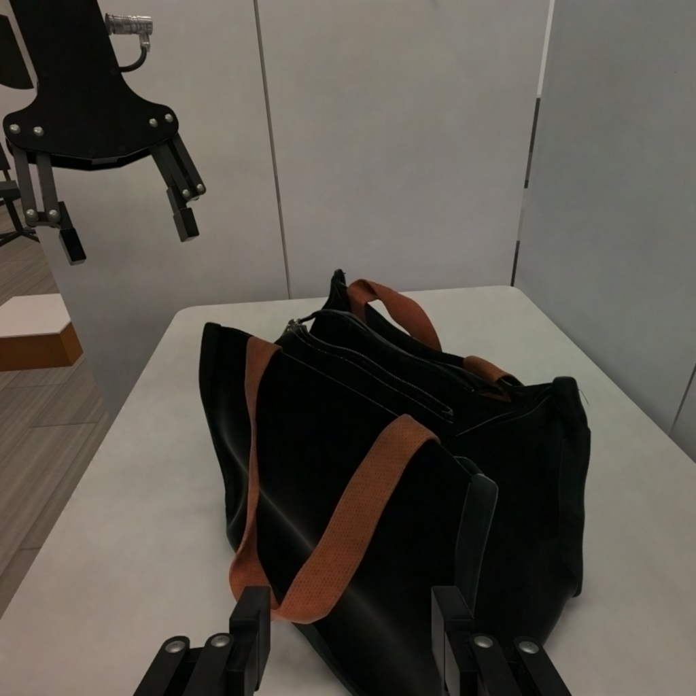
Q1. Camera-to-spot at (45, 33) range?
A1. 0.246 m.

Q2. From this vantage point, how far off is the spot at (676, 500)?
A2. 0.402 m.

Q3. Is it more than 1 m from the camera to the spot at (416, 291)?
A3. No.

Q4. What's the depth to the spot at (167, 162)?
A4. 0.284 m.

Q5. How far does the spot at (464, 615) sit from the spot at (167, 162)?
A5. 0.282 m.

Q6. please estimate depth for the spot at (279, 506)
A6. 0.294 m.

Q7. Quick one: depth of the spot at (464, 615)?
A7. 0.121 m.

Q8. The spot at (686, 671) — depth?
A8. 0.289 m.

